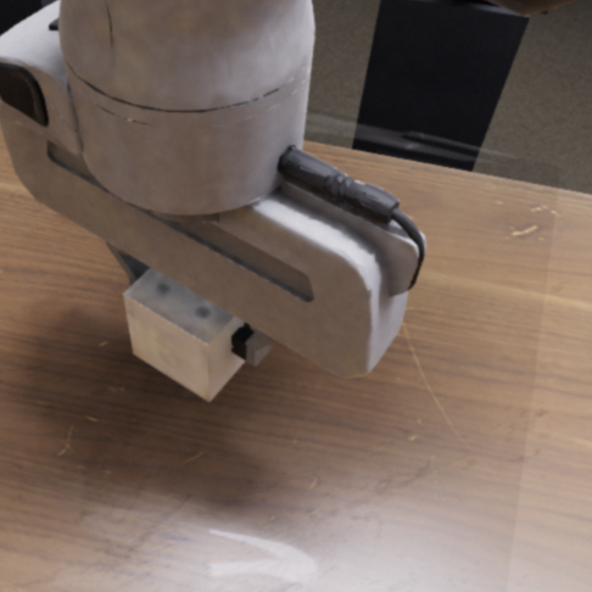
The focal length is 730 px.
How far off is the surface at column 222, row 377 from whoever took this picture?
Answer: Maybe 0.379 m.
depth check: the surface at column 267, row 101 beyond the surface at column 62, row 197?
Answer: Nope
Which one is farther, camera-wise: the surface at column 564, row 577 or the surface at column 134, row 56?
Answer: The surface at column 564, row 577 is further.
Camera-to-surface at column 286, row 70 range?
Answer: I'd estimate 0.240 m.
I want to know how far the surface at column 42, row 100 is from the camera.
Answer: It's 0.273 m away.
